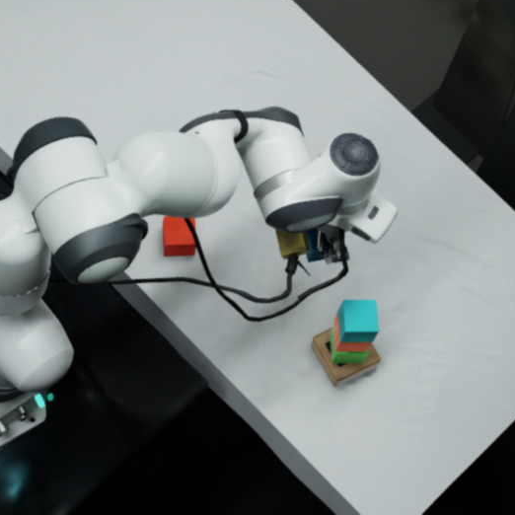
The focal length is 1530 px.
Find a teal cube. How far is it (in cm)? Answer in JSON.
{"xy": [355, 318], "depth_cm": 242.8}
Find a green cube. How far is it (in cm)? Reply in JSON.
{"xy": [356, 357], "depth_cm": 254.1}
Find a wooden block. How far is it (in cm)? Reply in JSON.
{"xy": [334, 370], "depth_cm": 256.3}
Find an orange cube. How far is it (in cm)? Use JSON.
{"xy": [361, 346], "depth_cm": 249.7}
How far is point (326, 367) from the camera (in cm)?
258.1
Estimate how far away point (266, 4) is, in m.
2.869
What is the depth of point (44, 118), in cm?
275.1
